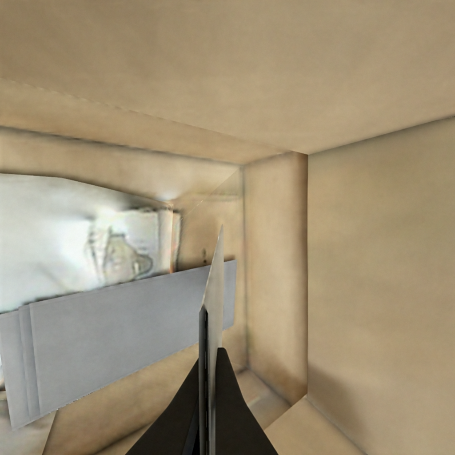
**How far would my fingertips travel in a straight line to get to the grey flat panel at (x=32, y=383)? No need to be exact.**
6in away.

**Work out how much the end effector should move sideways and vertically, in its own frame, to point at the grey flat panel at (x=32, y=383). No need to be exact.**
Move 5in left and 3in down.

